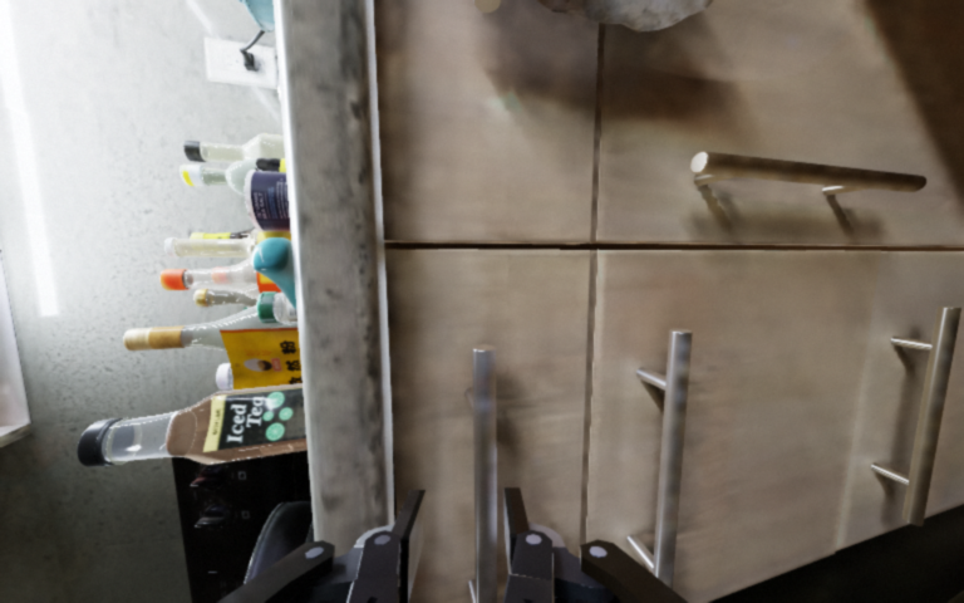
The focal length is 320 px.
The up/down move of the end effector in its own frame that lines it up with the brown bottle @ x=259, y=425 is 0.1 cm up.
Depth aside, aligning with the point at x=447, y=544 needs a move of 1.4 cm left and 5.1 cm down.
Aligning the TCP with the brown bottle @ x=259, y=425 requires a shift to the left.
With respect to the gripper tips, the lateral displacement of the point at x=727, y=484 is 21.2 cm right.
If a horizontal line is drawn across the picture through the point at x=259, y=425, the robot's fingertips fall below it.
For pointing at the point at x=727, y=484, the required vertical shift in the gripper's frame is down.
